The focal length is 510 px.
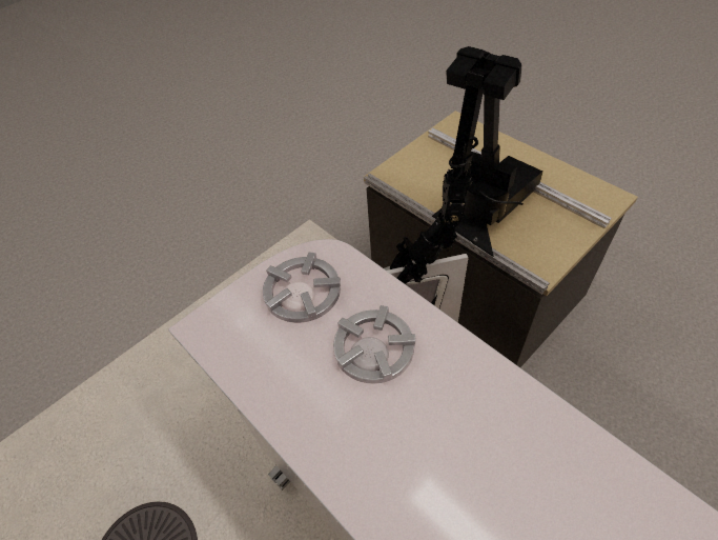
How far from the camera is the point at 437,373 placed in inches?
30.86

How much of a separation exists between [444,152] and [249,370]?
78.6 cm

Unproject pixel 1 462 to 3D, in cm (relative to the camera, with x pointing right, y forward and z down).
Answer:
(-88.8, 124.6, 47.8)

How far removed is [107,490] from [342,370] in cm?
78.0

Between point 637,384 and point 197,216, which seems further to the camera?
point 197,216

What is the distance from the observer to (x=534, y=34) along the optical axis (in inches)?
92.84

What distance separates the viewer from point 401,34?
244.5cm

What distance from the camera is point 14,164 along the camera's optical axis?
200.7cm

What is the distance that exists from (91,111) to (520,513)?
2.312 metres

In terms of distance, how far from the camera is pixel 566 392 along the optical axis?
4.155 feet

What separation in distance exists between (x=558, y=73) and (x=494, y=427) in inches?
74.08

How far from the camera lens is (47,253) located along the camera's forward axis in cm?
168.8

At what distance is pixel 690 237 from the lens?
5.079 feet

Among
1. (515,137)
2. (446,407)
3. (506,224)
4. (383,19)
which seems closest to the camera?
(446,407)

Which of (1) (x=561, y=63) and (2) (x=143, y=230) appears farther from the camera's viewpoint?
(1) (x=561, y=63)

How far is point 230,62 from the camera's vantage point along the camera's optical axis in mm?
2389

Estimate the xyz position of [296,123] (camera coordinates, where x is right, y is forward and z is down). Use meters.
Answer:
(-0.251, 2.049, -0.590)

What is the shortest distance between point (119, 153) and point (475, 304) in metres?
1.562

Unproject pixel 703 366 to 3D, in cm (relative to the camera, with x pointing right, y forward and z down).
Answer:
(86.8, 128.5, 24.4)

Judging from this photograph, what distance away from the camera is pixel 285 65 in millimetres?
2337

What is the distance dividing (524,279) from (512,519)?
50.5cm

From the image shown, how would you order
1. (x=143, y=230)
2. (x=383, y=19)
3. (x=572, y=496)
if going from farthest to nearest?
(x=383, y=19), (x=143, y=230), (x=572, y=496)
